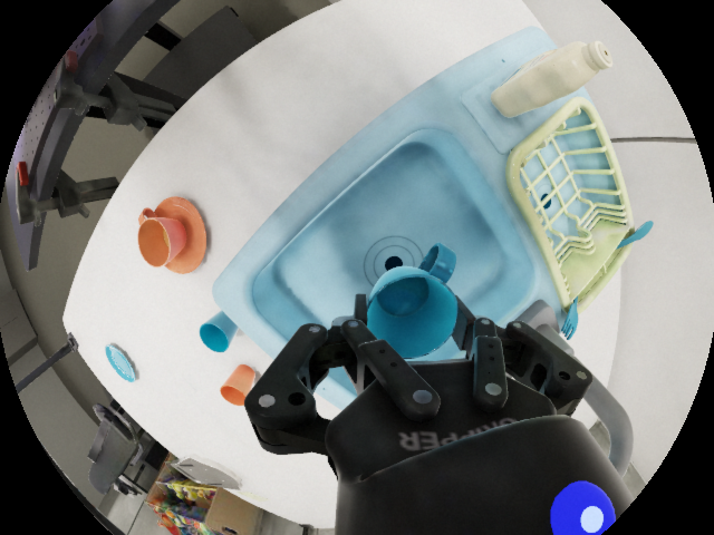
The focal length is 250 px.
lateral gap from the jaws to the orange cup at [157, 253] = 28.1 centimetres left.
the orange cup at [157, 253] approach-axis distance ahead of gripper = 7.9 centimetres.
